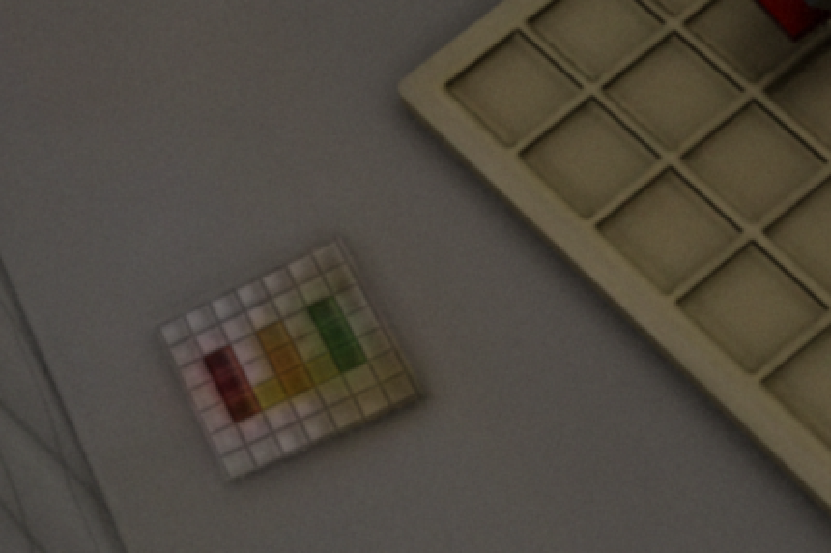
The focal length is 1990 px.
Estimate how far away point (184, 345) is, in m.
0.50
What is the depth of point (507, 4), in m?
0.53
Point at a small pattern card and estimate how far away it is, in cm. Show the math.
Position in the image: (283, 381)
Endpoints: (193, 407), (383, 315)
Apparent size = sqrt((383 - 193)^2 + (407 - 315)^2) = 211 px
Physical size: about 5.3 cm
Distance from the camera = focal length * physical size / apparent size = 1990 * 5.3 / 211 = 50.0 cm
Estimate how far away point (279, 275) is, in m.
0.51
